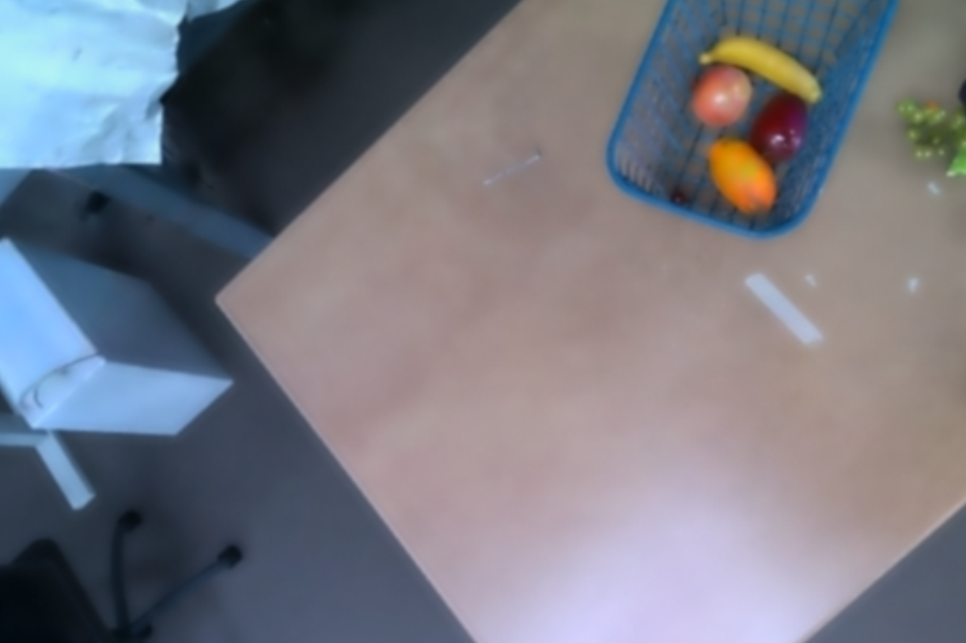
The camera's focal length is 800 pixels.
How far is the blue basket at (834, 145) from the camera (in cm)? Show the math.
Actual span ~ 24.6 cm
Edge pixels: (653, 35), (851, 117)
Span in the image = sqrt((851 - 653)**2 + (117 - 35)**2) = 214 px
Depth = focal length * actual span / span in the image = 800 * 24.6 / 214 = 92.0 cm
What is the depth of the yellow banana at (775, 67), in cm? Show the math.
Actual span ~ 13.9 cm
Edge pixels: (714, 45), (816, 82)
Span in the image = sqrt((816 - 714)**2 + (82 - 45)**2) = 109 px
Depth = focal length * actual span / span in the image = 800 * 13.9 / 109 = 102.0 cm
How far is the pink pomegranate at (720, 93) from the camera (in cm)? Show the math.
Actual span ~ 7.5 cm
Edge pixels: (720, 64), (720, 125)
Span in the image = 125 - 64 = 61 px
Depth = focal length * actual span / span in the image = 800 * 7.5 / 61 = 98.4 cm
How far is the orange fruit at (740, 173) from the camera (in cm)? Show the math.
Actual span ~ 11.0 cm
Edge pixels: (712, 145), (771, 204)
Span in the image = sqrt((771 - 712)**2 + (204 - 145)**2) = 83 px
Depth = focal length * actual span / span in the image = 800 * 11.0 / 83 = 106.0 cm
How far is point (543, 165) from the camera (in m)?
1.136
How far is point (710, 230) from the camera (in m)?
1.067
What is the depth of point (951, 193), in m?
1.002
